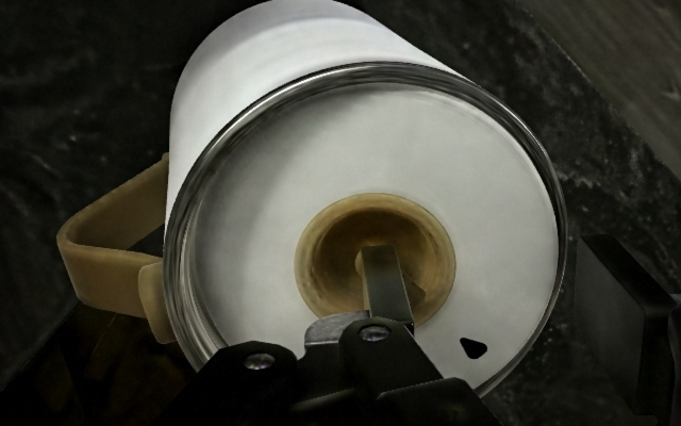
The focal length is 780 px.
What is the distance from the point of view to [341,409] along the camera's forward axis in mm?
121

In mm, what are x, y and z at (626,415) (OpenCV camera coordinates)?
(136, 97, 372)

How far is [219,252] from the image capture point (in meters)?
0.177

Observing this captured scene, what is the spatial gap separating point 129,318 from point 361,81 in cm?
37.4

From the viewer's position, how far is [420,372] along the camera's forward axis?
4.44 inches

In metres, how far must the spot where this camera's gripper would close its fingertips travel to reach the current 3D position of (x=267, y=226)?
0.049

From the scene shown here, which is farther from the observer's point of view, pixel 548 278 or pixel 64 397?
pixel 64 397

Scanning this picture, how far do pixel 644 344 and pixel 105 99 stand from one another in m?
0.206

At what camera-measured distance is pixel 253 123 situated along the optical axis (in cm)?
15.7

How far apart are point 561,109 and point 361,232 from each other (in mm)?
159

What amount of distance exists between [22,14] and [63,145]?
4.7 cm

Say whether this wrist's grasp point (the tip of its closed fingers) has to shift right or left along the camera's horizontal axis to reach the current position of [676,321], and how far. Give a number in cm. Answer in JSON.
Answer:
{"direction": "right", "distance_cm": 2.2}

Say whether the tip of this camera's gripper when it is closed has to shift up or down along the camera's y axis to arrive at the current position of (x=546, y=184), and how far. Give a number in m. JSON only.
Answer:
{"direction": "up", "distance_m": 0.020}

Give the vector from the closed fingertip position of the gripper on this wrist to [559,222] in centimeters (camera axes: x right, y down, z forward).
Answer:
(1.8, -1.2, 0.5)

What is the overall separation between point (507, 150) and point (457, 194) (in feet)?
0.046

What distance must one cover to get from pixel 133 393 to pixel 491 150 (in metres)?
0.394

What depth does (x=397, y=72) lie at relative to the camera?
159mm

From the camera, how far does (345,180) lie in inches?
6.62

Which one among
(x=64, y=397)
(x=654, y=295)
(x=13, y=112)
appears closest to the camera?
(x=654, y=295)

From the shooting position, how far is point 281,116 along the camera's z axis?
164 millimetres

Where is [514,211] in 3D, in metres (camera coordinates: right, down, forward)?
(0.038, 0.000, 0.170)

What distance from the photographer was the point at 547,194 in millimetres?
170

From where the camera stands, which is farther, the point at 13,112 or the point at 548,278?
the point at 13,112

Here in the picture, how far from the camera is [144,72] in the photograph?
27.6 cm

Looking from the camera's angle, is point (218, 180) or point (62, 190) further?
point (62, 190)

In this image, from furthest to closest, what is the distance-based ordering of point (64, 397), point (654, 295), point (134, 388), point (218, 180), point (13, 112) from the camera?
point (64, 397) > point (134, 388) > point (13, 112) > point (218, 180) > point (654, 295)

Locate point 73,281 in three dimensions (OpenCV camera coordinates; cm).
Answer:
(-7.3, 1.9, 21.3)
